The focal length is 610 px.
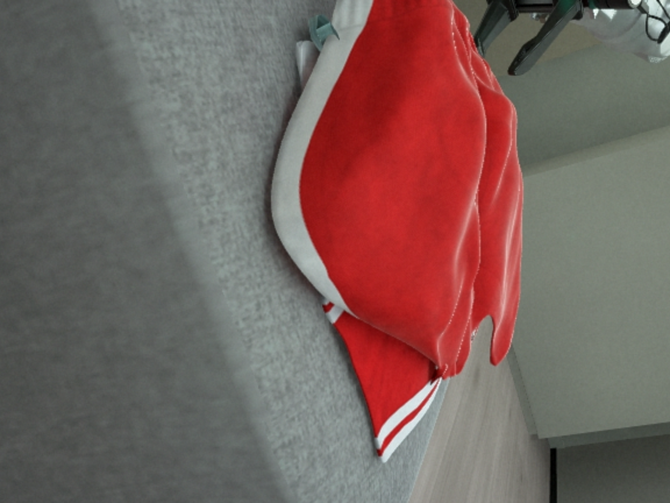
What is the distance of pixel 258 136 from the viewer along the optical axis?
279mm

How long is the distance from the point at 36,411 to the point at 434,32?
0.886 ft

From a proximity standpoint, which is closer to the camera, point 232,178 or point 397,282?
point 232,178

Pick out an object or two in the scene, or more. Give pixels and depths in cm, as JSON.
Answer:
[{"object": "red garment", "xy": [401, 190], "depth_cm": 27.9}]

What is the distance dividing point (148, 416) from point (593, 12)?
18.01 inches

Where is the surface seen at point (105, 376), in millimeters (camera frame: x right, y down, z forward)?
(-105, 58, 287)

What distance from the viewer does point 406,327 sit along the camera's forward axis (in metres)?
0.306

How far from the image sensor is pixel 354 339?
0.304 meters

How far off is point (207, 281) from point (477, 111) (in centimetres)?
15.8

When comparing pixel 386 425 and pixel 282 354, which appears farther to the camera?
pixel 386 425

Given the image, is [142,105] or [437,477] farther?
[437,477]

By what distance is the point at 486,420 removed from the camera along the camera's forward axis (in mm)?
2074

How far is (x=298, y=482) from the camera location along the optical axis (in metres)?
0.278

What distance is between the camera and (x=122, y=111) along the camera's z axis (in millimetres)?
245

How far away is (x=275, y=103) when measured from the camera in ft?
0.952

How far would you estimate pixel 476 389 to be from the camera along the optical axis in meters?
2.042

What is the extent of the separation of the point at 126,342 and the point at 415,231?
141mm

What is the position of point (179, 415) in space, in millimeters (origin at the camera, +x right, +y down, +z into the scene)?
(-70, 74, 279)
